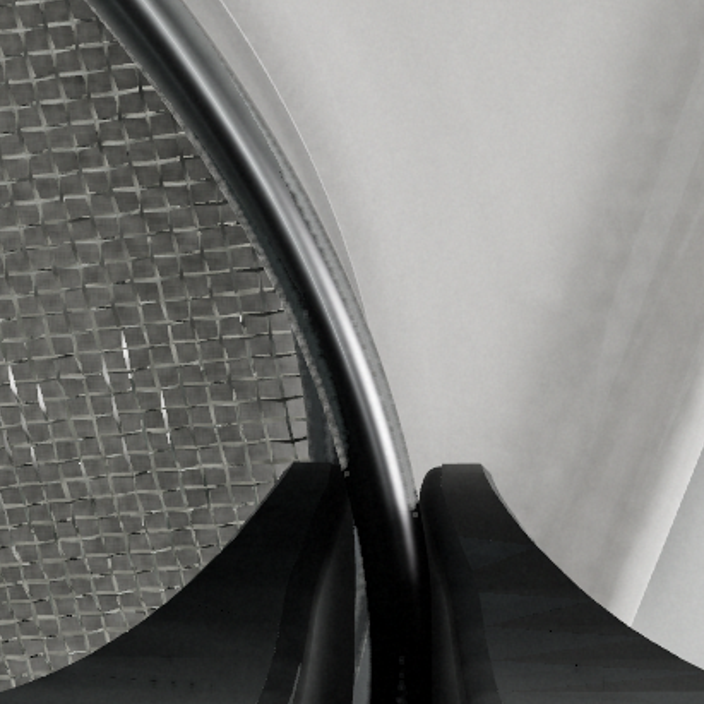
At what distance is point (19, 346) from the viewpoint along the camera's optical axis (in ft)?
0.576

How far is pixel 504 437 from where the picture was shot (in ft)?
0.585

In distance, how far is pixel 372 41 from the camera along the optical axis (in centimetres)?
15.7

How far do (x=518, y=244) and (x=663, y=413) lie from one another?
2.6cm

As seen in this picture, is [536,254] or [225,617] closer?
[225,617]

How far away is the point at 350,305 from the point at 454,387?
61mm

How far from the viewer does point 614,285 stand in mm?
168

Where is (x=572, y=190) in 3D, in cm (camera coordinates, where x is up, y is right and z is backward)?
(1.8, 2.5, -16.4)

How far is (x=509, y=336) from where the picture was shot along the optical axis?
172 mm

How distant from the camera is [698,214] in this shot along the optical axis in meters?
0.159

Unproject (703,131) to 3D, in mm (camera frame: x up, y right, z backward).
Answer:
(24, 38, -157)

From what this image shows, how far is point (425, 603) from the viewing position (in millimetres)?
128

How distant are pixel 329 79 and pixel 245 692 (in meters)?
0.085

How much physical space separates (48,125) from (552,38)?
0.054 metres

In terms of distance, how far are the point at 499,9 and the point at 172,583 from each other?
85 millimetres

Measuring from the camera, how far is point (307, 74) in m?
0.159

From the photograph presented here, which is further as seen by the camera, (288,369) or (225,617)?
(288,369)

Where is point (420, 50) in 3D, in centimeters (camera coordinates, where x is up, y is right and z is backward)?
(3.3, 0.7, -15.7)

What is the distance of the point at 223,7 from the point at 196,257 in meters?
0.036

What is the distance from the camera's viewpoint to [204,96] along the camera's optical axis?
0.358ft
